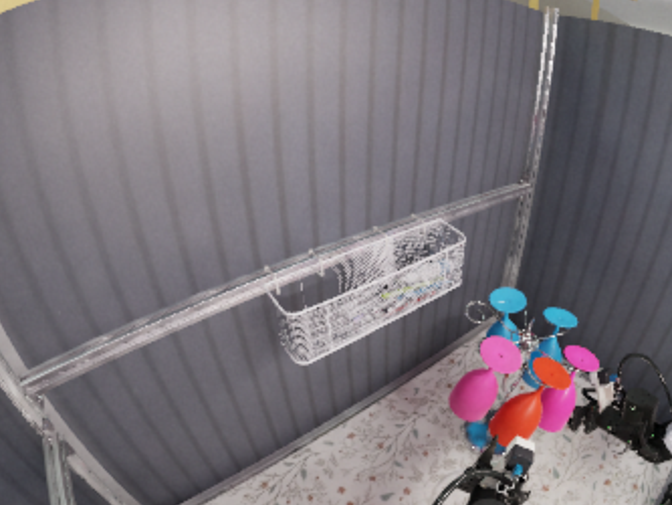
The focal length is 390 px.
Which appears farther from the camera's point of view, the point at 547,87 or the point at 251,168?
the point at 547,87

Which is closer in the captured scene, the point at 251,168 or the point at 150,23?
the point at 150,23

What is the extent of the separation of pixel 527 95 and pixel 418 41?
1.350 ft

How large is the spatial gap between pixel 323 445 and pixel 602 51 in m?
1.141

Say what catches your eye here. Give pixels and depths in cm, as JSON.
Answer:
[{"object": "pink wine glass", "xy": [479, 392], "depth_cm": 61.4}, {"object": "white mesh basket", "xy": [364, 330], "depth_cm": 65.3}]

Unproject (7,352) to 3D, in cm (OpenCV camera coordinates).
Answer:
(-49.2, 12.2, 42.7)

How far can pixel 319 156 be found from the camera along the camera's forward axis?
618 mm

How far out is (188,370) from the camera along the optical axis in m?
0.637

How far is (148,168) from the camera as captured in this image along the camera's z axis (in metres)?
0.476

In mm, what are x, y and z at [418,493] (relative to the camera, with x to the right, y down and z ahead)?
(161, 509, 706)

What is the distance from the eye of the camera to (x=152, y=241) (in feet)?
1.705

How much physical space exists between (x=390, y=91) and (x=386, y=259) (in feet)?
1.013

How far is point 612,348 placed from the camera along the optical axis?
0.879m

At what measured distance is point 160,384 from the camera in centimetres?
61.0

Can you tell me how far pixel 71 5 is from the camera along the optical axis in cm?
32.8

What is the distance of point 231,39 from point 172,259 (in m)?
0.314

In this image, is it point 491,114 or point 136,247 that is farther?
point 491,114

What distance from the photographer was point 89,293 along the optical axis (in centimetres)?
48.8
